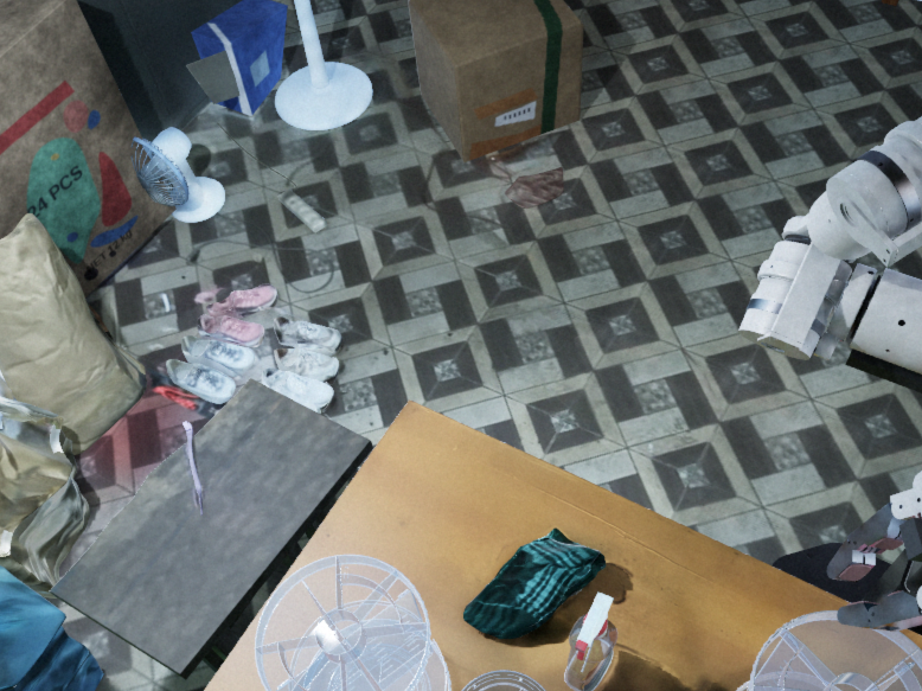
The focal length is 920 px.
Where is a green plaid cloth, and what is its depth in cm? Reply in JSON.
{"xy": [551, 560], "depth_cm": 147.4}
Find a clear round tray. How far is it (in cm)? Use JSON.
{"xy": [858, 677], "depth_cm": 109.5}
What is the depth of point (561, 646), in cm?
146.2
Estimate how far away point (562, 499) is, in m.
1.597
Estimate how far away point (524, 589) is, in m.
1.464
